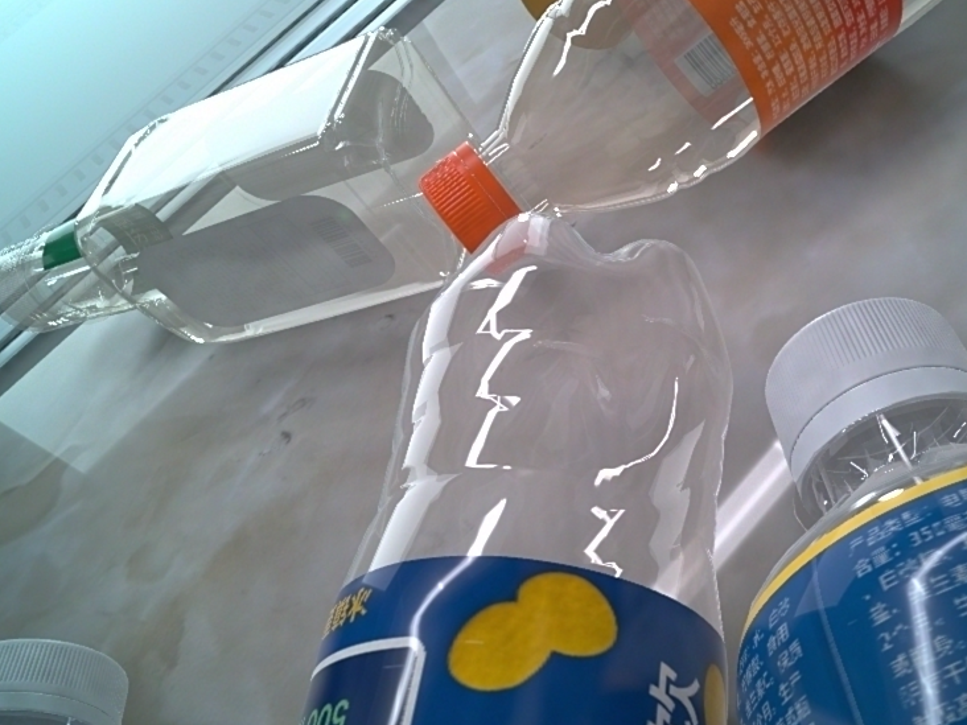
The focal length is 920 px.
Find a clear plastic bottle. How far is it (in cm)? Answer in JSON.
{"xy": [293, 202], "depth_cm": 22.5}
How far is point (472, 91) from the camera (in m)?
0.32
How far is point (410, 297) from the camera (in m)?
0.26
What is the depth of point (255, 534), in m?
0.23
